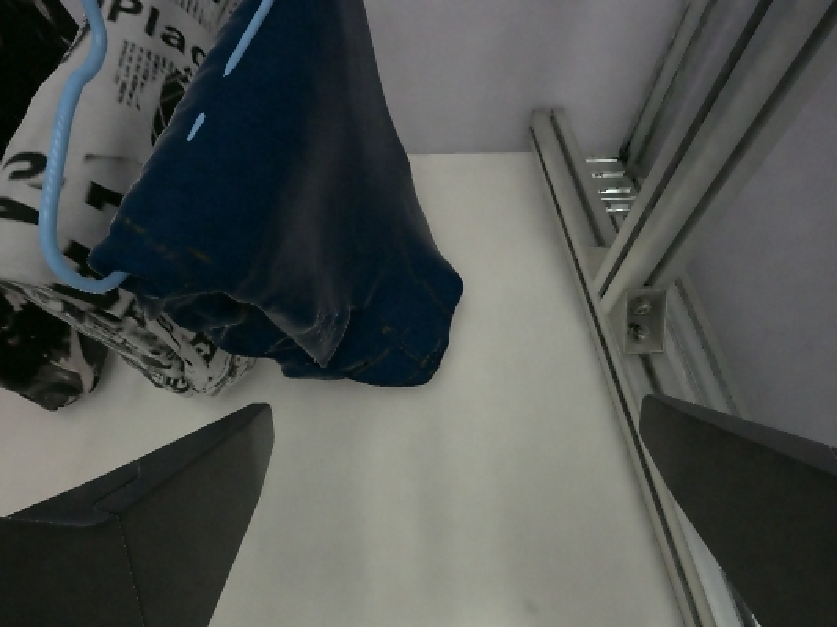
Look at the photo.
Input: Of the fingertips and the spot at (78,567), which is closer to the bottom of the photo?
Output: The spot at (78,567) is closer to the bottom edge than the fingertips.
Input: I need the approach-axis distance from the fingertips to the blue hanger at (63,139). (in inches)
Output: Something like 1.3 in.
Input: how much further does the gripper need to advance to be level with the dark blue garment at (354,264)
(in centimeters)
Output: Something like 23.7 cm.
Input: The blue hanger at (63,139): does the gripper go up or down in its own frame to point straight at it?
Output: Shift up.
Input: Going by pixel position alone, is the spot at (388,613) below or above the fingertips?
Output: In the picture, the spot at (388,613) is below the fingertips.
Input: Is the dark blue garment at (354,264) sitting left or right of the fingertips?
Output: The dark blue garment at (354,264)? left.
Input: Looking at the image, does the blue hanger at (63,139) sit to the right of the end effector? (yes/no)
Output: No.
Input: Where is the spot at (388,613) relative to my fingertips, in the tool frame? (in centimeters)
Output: It's 2.0 cm left, 23.4 cm down and 15.3 cm forward.
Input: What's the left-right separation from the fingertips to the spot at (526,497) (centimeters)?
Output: About 8.6 cm right.
